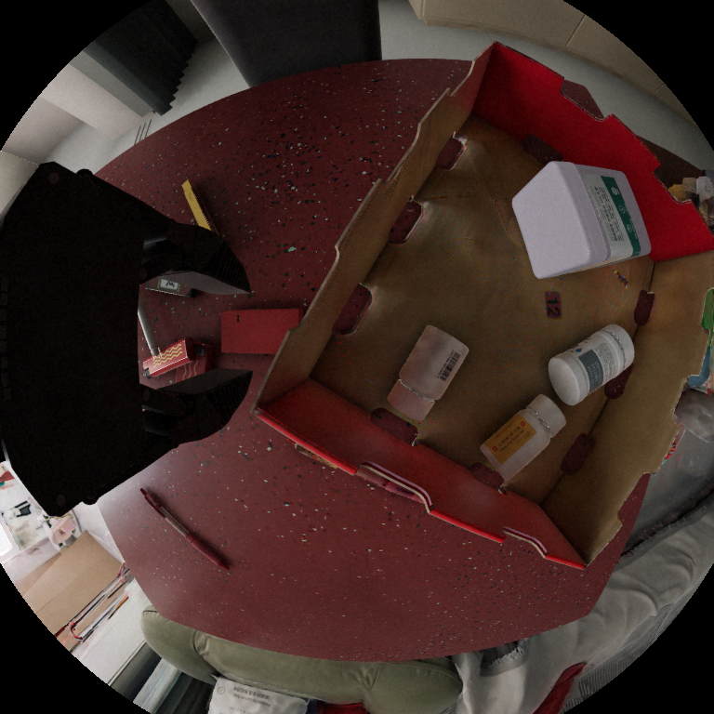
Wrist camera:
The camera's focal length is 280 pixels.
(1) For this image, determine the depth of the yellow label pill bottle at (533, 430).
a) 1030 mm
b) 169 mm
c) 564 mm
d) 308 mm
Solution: b)
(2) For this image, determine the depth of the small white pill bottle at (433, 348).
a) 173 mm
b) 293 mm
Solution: a)
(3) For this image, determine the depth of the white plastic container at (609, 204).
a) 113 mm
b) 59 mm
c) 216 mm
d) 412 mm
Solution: a)
